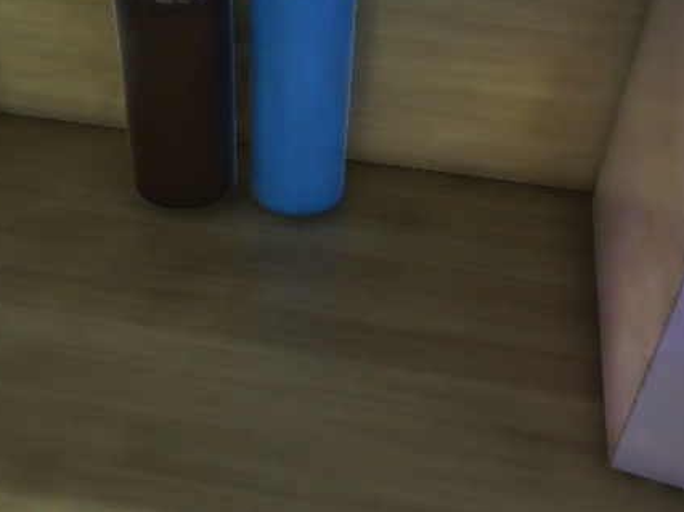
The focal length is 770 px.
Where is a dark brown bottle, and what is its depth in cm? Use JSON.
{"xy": [190, 47], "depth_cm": 28.0}
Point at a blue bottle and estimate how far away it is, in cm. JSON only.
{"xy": [313, 52], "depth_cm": 27.9}
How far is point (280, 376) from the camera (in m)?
0.249
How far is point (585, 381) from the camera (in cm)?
25.4
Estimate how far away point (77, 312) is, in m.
0.268
